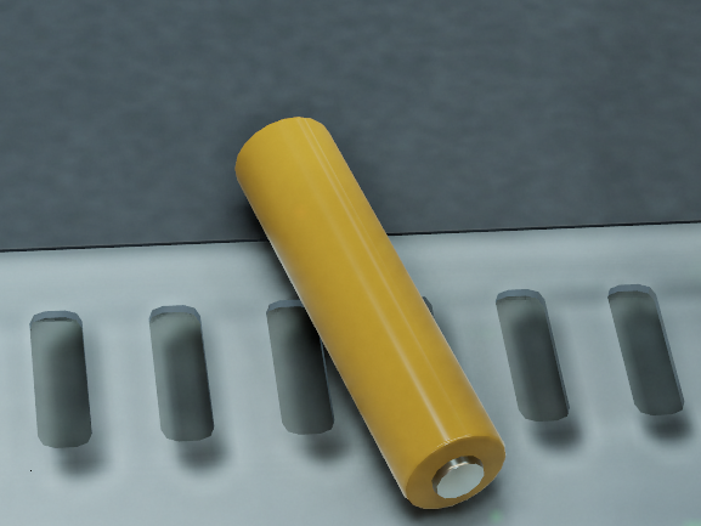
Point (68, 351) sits 279 millimeters from the camera.
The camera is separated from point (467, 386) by 265 millimeters.
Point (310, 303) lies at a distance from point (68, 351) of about 24 millimeters.
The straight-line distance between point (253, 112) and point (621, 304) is 43 millimeters.
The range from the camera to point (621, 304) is 288 millimeters.
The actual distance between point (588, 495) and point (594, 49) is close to 60 millimeters.
